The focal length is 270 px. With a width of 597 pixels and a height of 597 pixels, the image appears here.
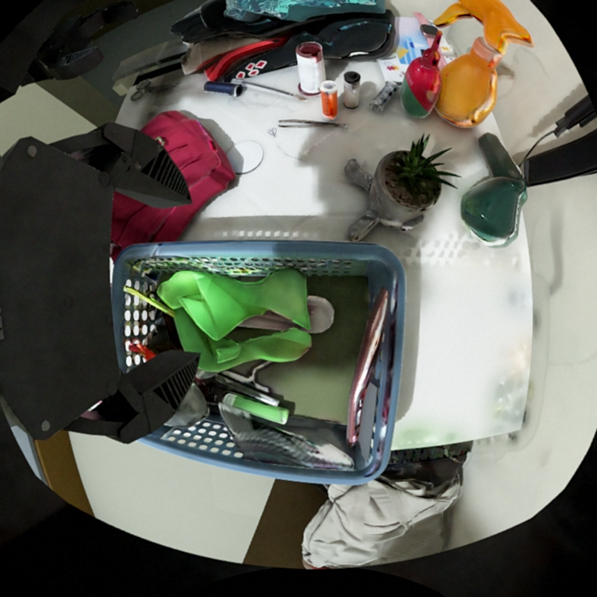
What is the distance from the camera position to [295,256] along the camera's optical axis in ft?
0.735

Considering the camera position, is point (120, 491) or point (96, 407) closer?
point (96, 407)

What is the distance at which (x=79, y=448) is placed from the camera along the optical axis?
109.4 centimetres

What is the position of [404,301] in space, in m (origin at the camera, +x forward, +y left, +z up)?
(0.209, -0.087, -0.003)

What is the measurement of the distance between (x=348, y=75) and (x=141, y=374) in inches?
14.01

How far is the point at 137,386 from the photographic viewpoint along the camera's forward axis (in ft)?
0.360

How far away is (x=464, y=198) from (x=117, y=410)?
13.93 inches

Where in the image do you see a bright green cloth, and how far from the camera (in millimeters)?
[212,311], 224 millimeters

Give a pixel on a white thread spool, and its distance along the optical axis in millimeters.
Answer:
[306, 85], 280 millimeters

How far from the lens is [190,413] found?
0.847 feet

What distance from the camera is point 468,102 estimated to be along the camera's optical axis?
8.37 inches

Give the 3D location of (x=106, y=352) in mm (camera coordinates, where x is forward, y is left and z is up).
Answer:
(73, 64, -18)

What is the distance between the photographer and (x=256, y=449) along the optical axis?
0.241 meters

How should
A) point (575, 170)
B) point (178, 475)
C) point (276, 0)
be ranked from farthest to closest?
1. point (178, 475)
2. point (276, 0)
3. point (575, 170)

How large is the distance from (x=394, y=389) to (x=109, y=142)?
0.807ft

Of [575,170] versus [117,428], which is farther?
[575,170]

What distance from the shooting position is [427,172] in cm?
19.8

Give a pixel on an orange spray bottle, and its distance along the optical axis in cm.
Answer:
[469, 99], 21.0 cm

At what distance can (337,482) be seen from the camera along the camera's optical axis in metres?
0.208

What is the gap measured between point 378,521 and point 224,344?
0.379 m

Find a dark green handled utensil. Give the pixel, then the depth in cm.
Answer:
(494, 200), 20.7 cm
